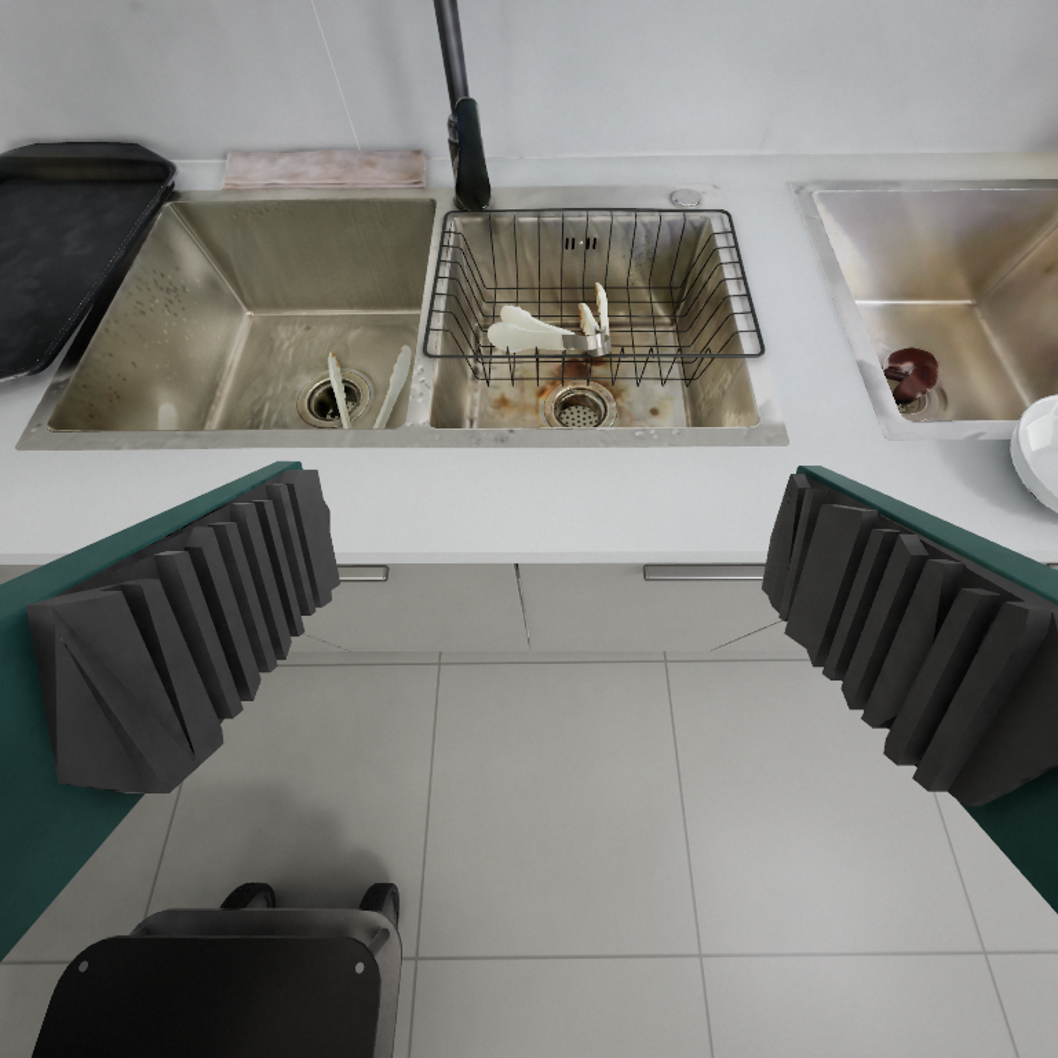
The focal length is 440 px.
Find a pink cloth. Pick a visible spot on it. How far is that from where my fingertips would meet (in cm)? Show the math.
Where the fingertips would meet: pixel (548, 529), depth ≈ 8.1 cm
Pink cloth: pixel (283, 175), depth ≈ 60.9 cm
Forward = object depth - fingertip depth = 60.9 - 8.1 = 52.8 cm
Right of the fingertips ≈ -35.5 cm
Down from the fingertips ≈ -48.6 cm
Distance = √(forward² + right² + down²) = √(52.8² + (-35.5)² + (-48.6)²) = 80.1 cm
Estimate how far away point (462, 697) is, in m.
1.14
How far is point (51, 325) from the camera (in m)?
0.49
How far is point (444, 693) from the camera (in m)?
1.15
